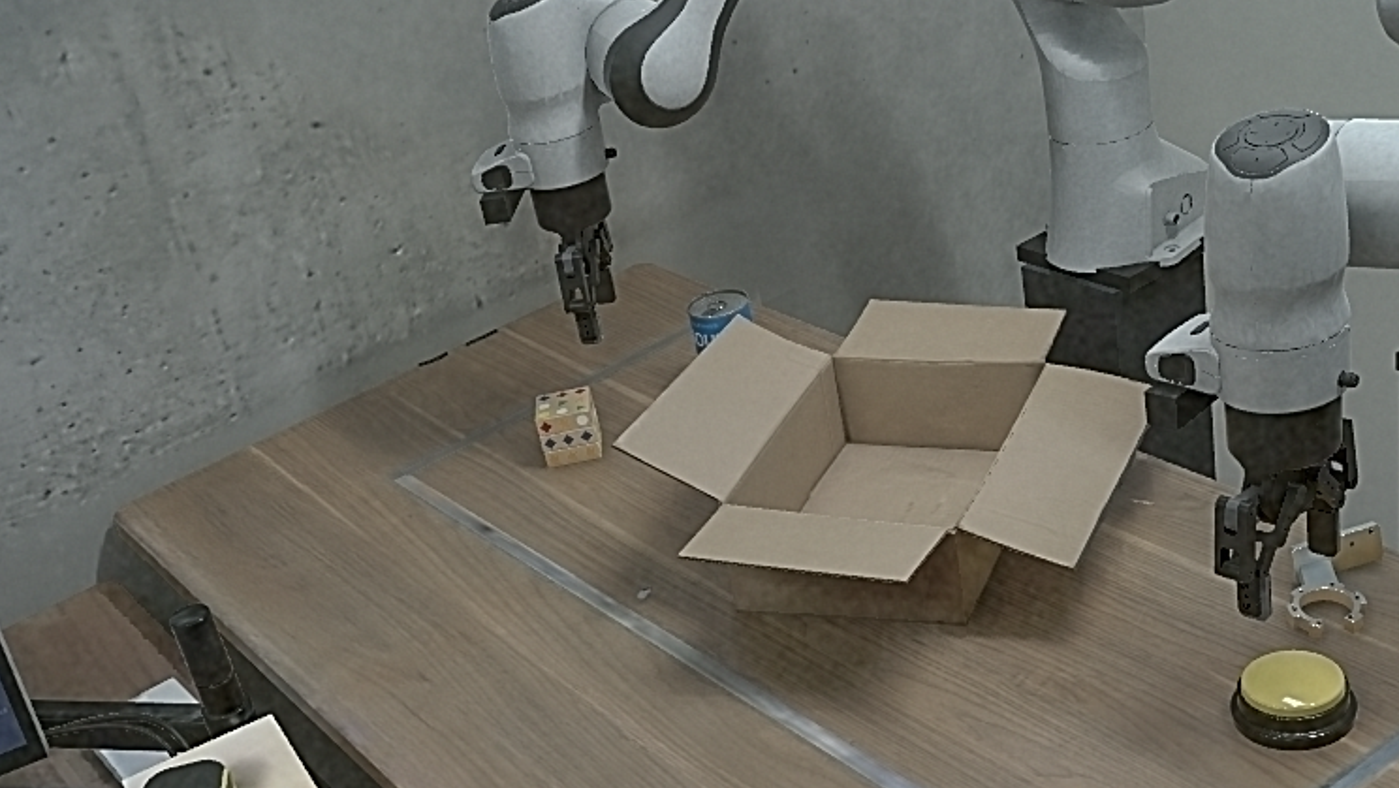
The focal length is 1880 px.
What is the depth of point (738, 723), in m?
1.513
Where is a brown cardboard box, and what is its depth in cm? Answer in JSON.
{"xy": [939, 457], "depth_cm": 178.5}
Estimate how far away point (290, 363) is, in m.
2.157
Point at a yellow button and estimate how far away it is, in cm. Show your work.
Location: (1279, 687)
Edge pixels: (1230, 700), (1357, 700)
Span in pixels = 1357 - 1230 = 127 px
Physical span ≈ 8.8 cm
Distance = focal length × physical span / span in pixels = 1880 × 8.8 / 127 = 130.3 cm
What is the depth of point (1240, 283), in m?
1.189
